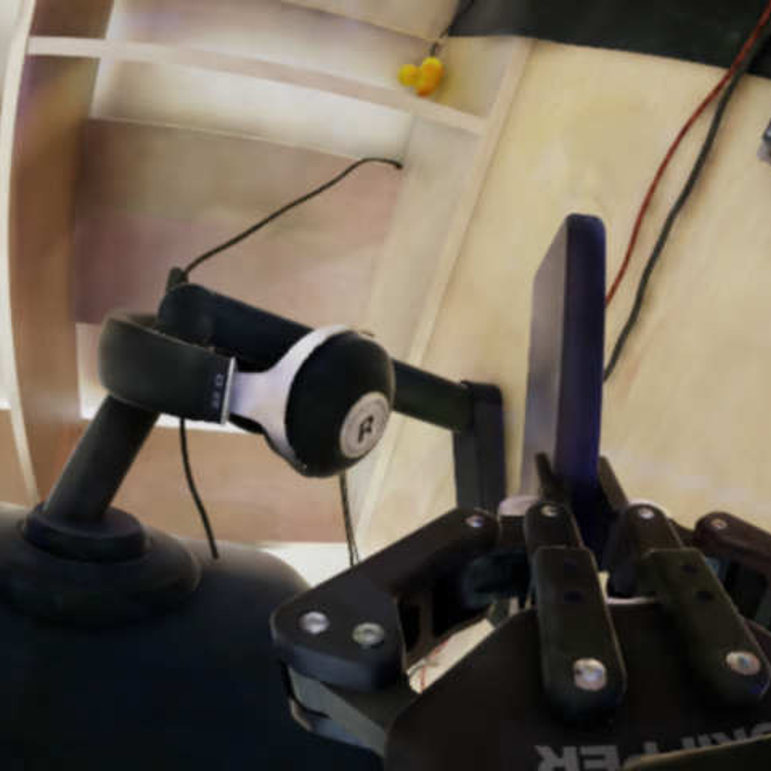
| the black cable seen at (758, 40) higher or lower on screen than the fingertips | higher |
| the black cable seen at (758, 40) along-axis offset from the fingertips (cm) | 11 |
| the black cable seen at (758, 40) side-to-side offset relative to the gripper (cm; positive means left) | -12 |
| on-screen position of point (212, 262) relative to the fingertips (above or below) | above |
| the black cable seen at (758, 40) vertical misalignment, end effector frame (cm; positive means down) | -20 |
